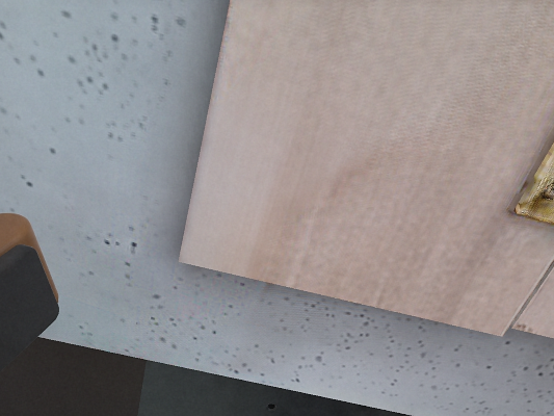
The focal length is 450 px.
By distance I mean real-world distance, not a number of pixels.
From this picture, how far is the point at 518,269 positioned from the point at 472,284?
0.070 feet

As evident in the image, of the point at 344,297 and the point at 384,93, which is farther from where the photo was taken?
the point at 344,297

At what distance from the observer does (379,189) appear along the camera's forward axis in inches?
7.60

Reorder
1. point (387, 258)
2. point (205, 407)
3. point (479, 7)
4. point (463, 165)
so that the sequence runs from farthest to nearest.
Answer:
point (205, 407) > point (387, 258) > point (463, 165) > point (479, 7)

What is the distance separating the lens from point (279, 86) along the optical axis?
17.4 centimetres

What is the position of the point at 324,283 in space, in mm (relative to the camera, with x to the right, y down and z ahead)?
(23, 36, 217)

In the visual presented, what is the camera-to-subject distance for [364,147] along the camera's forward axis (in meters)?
0.184

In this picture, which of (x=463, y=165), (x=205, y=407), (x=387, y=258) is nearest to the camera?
(x=463, y=165)

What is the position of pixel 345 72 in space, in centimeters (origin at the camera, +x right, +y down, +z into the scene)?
(2.6, -5.1, 17.0)

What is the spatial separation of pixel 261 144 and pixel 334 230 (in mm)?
52

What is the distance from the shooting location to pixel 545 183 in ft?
0.613

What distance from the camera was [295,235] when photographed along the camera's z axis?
0.672 feet

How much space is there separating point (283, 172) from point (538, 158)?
105mm

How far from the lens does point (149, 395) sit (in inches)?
20.84

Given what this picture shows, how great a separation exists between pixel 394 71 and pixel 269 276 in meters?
0.107

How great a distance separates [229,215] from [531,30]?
137mm

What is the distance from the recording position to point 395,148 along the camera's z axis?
0.604 feet

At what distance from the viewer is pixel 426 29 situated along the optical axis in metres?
0.163

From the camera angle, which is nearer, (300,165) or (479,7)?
(479,7)

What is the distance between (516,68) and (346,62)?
0.207 feet

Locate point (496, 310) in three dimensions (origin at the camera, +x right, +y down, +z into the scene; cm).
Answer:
(10.8, 5.0, 22.3)

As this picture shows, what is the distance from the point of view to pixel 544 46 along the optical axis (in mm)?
164

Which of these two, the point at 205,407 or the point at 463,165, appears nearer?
the point at 463,165
